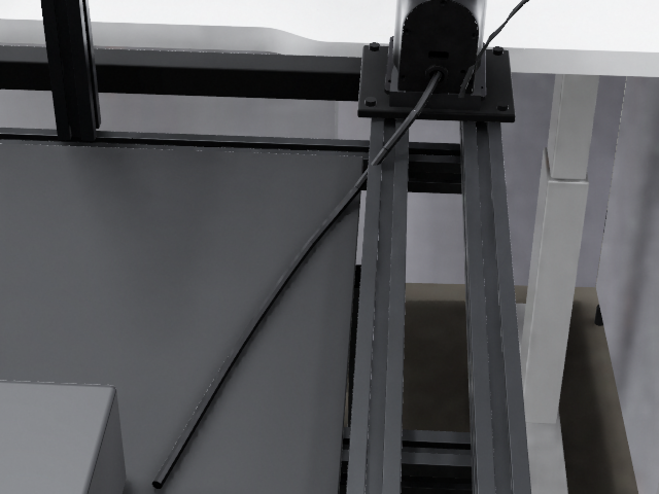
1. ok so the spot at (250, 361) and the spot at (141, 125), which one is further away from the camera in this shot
spot at (141, 125)
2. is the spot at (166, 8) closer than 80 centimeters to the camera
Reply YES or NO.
NO.
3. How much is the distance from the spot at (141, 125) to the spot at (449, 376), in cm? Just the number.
58
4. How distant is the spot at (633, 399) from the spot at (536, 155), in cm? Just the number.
39
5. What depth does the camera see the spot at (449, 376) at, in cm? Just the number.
201
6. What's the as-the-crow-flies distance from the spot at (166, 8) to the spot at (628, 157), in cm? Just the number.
83
